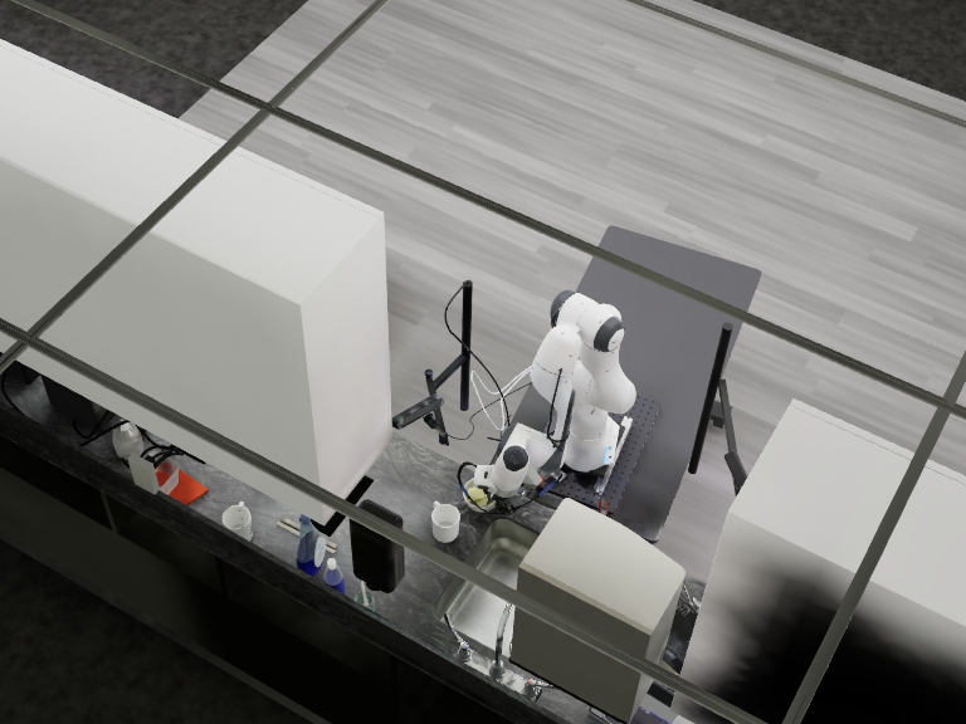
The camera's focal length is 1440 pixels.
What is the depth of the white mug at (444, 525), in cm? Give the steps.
Actual size ≈ 11.2 cm
Edge pixels: (442, 542), (447, 504)
Size in pixels = √((447 − 442)² + (542 − 504)²) = 38 px
Distance = focal length × actual size ÷ size in pixels = 1440 × 11.2 ÷ 38 = 424.4 cm
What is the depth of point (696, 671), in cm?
316.0
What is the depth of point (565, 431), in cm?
391.4
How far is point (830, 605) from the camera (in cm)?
271.9
